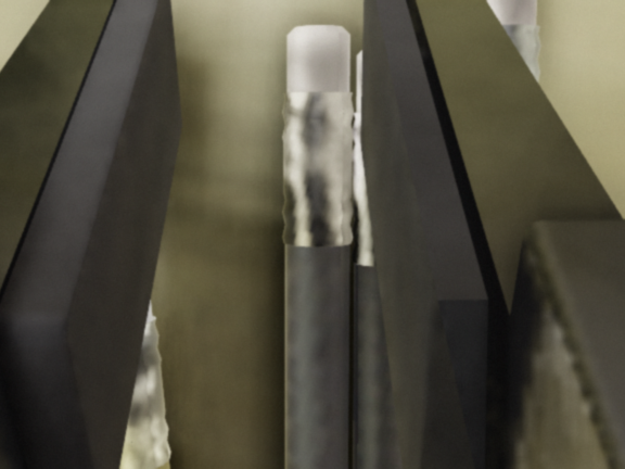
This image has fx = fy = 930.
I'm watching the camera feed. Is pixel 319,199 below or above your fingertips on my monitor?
Pixel 319,199 appears below the fingertips in the photo.

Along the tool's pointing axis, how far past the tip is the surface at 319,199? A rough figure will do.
The surface at 319,199: 1 cm.

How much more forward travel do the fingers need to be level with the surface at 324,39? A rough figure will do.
The surface at 324,39: 2 cm.

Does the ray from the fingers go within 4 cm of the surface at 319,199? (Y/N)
Y

